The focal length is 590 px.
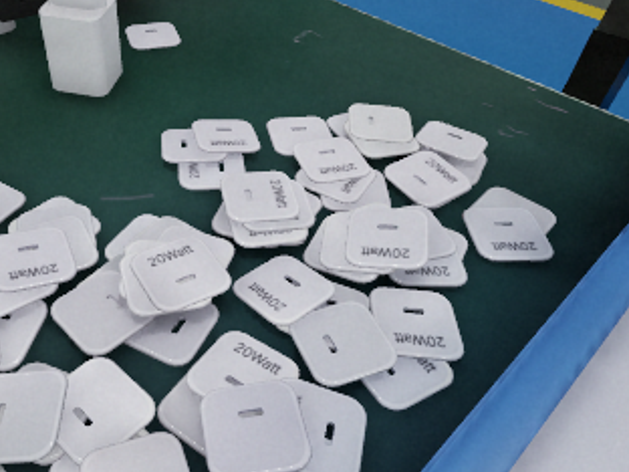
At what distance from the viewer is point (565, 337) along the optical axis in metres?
0.198

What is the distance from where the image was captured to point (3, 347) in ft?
0.621

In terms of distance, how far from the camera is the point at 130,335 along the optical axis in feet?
0.654

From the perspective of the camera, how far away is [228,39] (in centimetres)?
37.5

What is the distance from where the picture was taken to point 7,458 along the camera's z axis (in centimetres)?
16.0

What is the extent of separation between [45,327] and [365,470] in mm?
121

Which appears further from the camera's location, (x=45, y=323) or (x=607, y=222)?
(x=607, y=222)

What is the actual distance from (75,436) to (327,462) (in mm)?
78

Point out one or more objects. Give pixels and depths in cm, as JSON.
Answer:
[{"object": "face plate", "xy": [37, 422], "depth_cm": 16.8}]

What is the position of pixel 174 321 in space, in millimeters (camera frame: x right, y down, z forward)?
(-52, 32, 211)

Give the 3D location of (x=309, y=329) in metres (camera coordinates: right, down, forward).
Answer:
(-0.003, 0.034, 0.215)

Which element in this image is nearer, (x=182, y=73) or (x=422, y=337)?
(x=422, y=337)

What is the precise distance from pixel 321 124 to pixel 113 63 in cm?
11.9

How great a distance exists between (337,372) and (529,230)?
0.119 metres

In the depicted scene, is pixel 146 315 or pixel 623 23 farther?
pixel 623 23

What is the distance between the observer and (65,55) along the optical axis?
0.963 feet

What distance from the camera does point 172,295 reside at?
0.676 ft

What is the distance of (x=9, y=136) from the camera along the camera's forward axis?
27.6 centimetres
